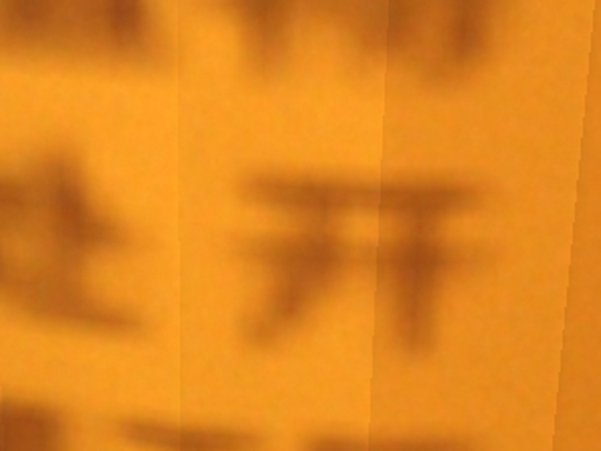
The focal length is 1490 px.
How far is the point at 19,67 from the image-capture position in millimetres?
41

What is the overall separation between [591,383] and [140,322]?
0.014m

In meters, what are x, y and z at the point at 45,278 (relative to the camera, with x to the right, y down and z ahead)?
(-0.007, 0.002, 0.044)

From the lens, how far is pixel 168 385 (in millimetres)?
44

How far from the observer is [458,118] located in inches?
1.62

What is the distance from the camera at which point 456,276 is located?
0.043m

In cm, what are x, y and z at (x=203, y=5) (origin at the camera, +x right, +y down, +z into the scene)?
(-0.3, -0.6, 4.0)

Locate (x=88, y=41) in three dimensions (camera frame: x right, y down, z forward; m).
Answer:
(-0.006, -0.005, 0.041)

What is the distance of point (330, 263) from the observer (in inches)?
1.68

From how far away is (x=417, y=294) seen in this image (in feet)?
0.141

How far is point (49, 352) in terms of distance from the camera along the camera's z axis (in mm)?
45

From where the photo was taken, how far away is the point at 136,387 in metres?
0.045

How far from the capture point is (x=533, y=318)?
44mm
